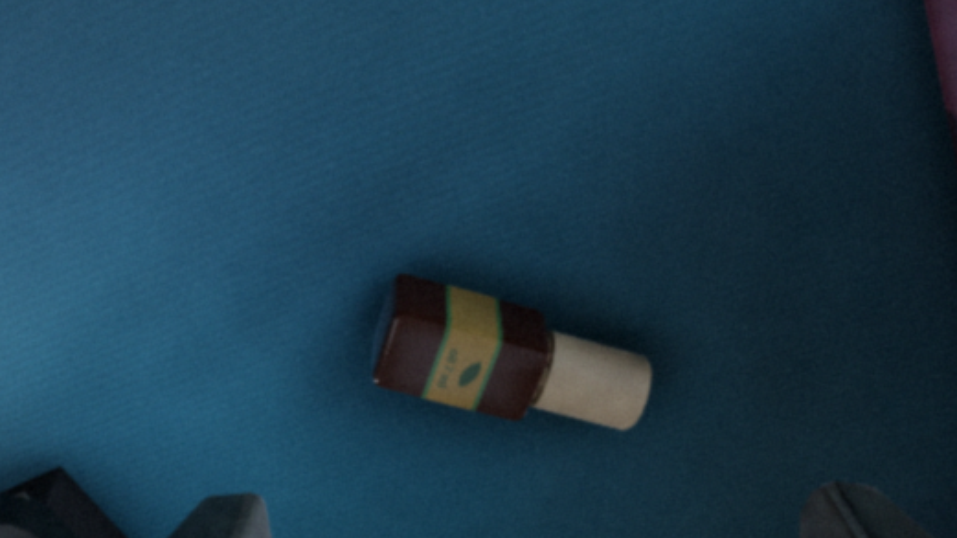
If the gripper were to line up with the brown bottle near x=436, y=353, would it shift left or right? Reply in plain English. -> left
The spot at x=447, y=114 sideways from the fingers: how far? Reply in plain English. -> 9 millimeters to the left to line up with the spot at x=447, y=114.
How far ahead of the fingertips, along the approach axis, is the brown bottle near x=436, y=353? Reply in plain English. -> About 126 millimeters, forward only.
